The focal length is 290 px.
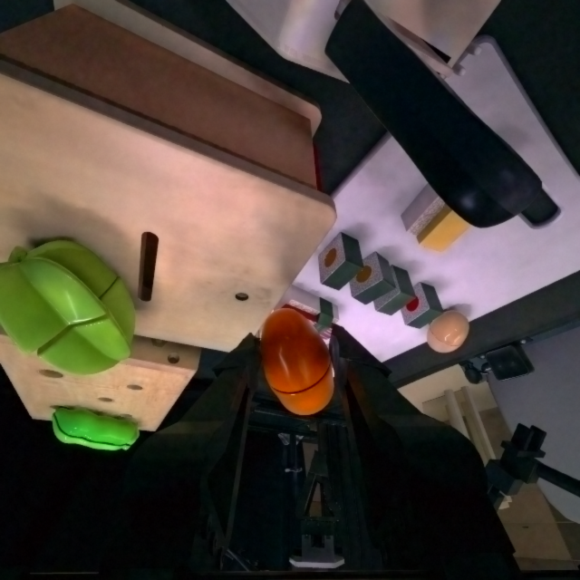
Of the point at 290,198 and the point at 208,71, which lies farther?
the point at 208,71

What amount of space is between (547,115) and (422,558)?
0.266m

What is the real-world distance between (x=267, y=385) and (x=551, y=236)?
0.490m

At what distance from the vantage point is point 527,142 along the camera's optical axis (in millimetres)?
206

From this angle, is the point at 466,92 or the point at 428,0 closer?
the point at 428,0

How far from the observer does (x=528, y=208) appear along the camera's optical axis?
0.260 meters

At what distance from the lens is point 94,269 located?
14.2 cm

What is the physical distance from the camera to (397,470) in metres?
0.107

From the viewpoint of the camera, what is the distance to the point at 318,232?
5.33 inches

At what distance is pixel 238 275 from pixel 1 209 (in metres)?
0.104

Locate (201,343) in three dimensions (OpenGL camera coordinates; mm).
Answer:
(-65, -39, -218)

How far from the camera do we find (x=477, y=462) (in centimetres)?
7.2

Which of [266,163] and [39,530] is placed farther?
[39,530]

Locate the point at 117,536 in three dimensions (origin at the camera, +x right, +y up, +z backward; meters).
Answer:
(-0.040, -0.057, -0.068)

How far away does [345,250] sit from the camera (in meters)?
0.253

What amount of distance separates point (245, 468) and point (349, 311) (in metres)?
0.593

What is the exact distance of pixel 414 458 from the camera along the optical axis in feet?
0.236
